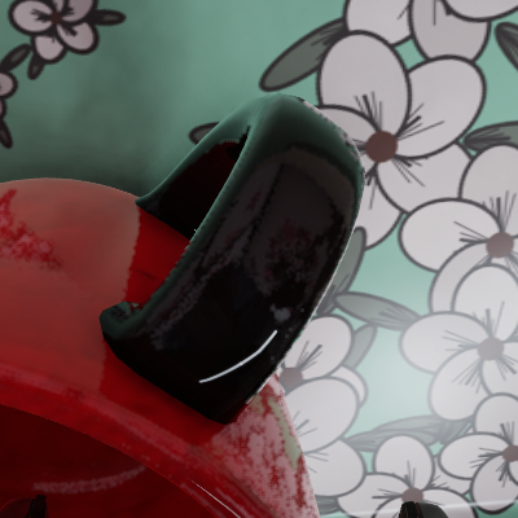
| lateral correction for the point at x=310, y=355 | right |
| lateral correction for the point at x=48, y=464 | left |
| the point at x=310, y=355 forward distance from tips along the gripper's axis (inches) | 2 |
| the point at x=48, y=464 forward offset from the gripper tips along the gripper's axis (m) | 0.04 |
